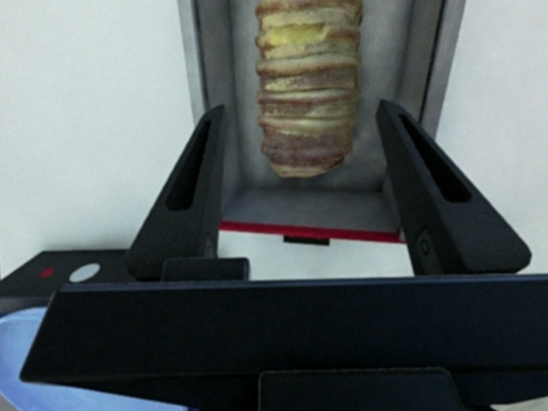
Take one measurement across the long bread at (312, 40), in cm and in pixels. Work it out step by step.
True size ≈ 6.6 cm
Opposite edges: (254, 38), (360, 42)
Size in the image = √((360 − 254)² + (42 − 38)²) = 106 px
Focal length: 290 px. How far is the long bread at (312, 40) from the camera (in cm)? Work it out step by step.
Depth = focal length × true size / size in the image = 290 × 6.6 / 106 = 18.1 cm
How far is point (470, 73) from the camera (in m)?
0.199
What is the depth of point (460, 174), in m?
0.086
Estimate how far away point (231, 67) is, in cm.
21.2
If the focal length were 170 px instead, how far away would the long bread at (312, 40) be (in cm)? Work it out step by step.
Depth = focal length × true size / size in the image = 170 × 6.6 / 106 = 10.6 cm
